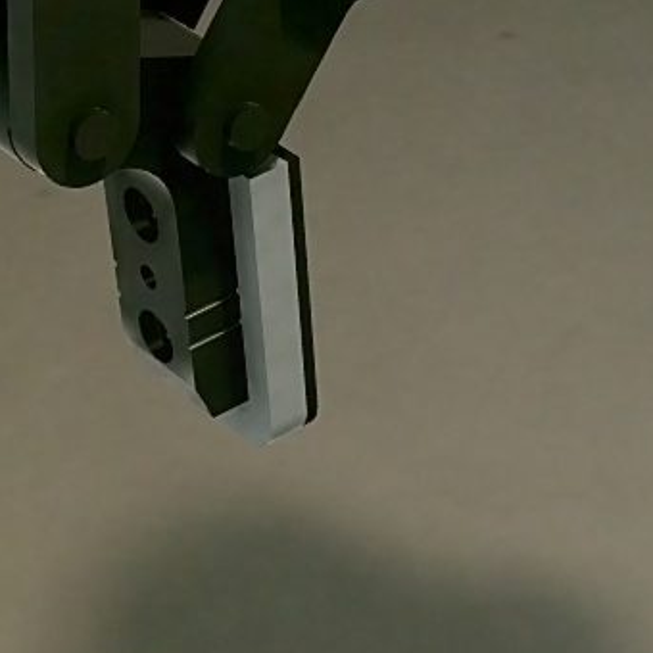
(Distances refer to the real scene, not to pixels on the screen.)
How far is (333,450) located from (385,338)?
0.502 ft

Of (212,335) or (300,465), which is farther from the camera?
(300,465)

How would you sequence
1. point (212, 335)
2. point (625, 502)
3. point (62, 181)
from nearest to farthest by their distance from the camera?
point (62, 181), point (212, 335), point (625, 502)

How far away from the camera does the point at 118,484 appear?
1.950 metres

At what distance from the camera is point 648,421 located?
1.964m

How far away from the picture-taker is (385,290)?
213.7 cm

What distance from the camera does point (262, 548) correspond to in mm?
1875

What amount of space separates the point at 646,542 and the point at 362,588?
8.67 inches

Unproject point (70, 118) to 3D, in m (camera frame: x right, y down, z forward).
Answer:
(-0.025, -0.020, 0.235)

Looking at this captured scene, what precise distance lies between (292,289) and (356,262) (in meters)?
1.911

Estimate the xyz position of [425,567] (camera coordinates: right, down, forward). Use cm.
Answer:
(7.5, 18.3, 184.3)

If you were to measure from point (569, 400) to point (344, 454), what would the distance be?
0.632 feet

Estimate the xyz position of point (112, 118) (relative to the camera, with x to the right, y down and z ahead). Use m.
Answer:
(-0.021, -0.020, 0.236)

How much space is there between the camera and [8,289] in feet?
7.162

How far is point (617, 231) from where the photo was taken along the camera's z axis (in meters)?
2.185

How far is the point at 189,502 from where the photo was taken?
1926 mm

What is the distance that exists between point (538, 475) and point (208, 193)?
1677mm

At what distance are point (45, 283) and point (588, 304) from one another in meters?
0.486

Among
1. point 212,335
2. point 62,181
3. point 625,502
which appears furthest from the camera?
point 625,502

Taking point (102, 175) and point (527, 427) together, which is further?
point (527, 427)

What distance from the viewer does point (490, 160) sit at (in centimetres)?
229.5

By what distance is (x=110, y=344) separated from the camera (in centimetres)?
210.4
